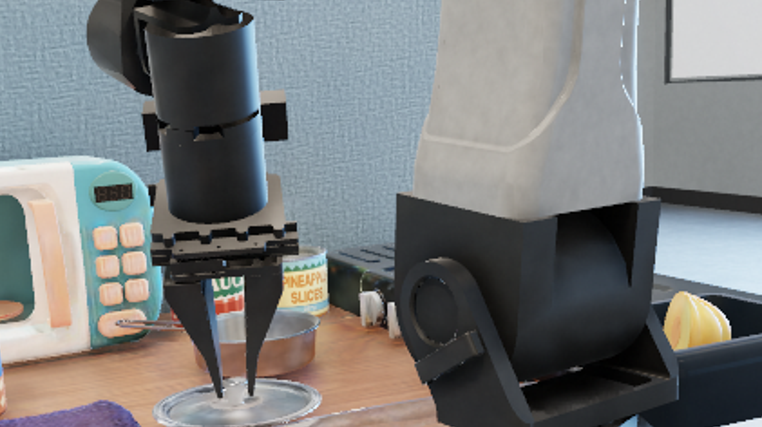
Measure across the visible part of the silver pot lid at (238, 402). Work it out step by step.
True size ≈ 9.9 cm
Opposite edges: (152, 410), (322, 396)
Apparent size = sqrt((322 - 152)^2 + (410 - 396)^2) = 171 px
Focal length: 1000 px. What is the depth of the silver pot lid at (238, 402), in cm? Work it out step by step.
Distance = focal length * true size / apparent size = 1000 * 9.9 / 171 = 57.9 cm
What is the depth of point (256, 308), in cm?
54.8
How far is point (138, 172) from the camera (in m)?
0.91
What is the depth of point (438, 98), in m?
0.34
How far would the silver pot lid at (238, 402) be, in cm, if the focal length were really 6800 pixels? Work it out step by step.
Distance = focal length * true size / apparent size = 6800 * 9.9 / 171 = 393.7 cm
